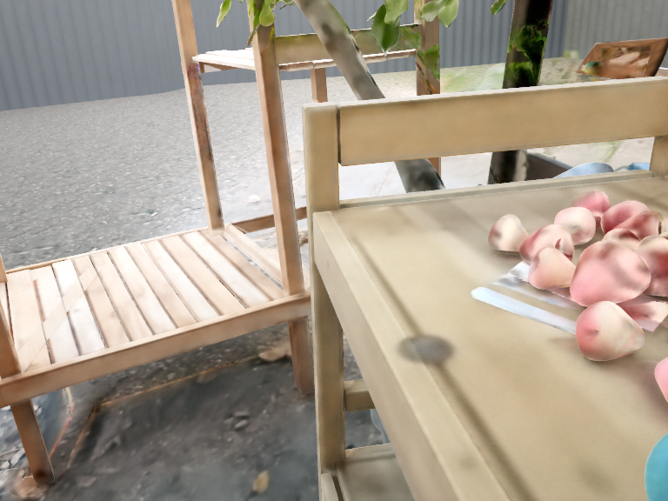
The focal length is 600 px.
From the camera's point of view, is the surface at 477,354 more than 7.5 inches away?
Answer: yes
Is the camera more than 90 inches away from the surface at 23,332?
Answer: no
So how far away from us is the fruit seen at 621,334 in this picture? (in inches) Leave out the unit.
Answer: 13.0
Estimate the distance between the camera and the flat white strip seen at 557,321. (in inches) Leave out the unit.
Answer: 15.2
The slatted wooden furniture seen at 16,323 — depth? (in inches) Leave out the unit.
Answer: 56.8
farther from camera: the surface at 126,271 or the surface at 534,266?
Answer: surface at 126,271
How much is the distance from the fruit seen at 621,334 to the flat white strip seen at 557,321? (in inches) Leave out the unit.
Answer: 2.2
